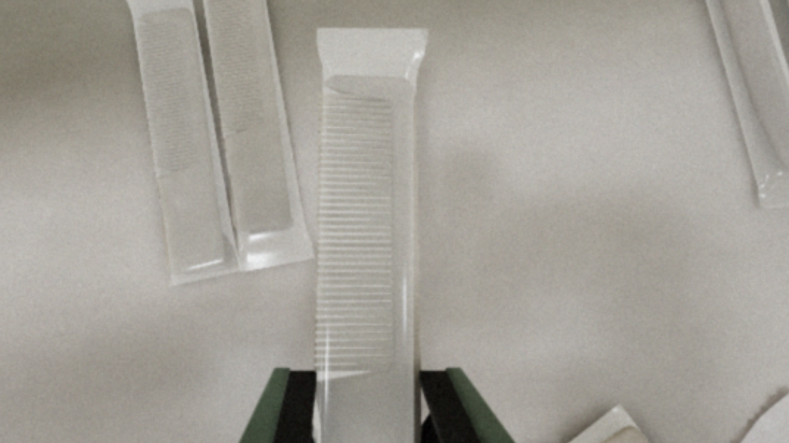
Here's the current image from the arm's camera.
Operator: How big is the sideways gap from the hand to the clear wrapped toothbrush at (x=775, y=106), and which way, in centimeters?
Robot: Around 20.2 cm right.
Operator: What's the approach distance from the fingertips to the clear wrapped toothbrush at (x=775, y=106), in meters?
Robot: 0.090 m along the approach axis.
